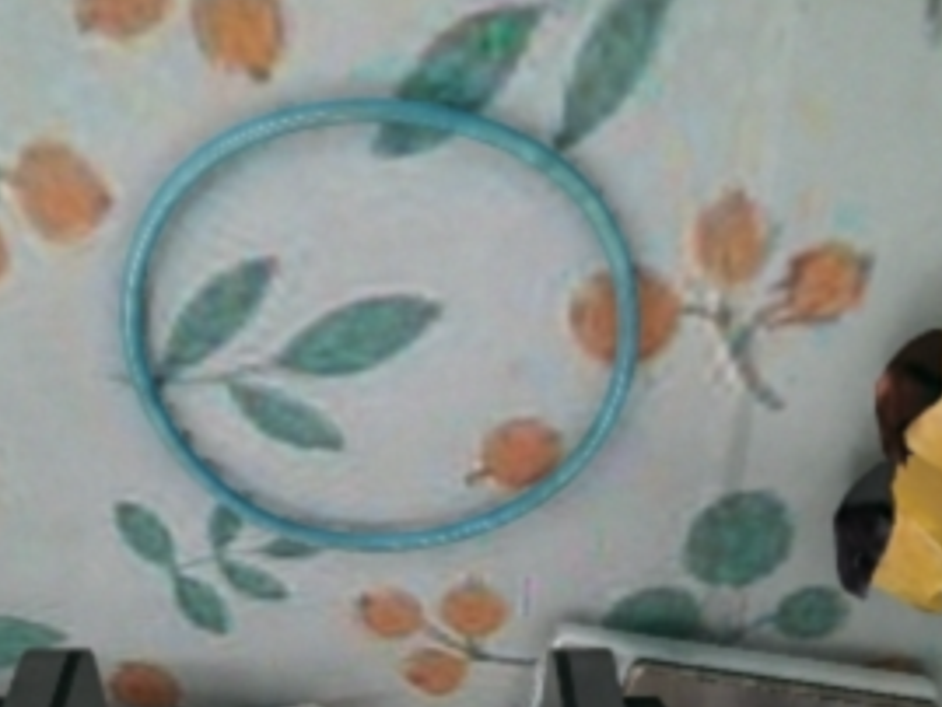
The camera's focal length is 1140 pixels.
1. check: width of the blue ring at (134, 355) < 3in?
no
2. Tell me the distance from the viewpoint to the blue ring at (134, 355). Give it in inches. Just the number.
11.5
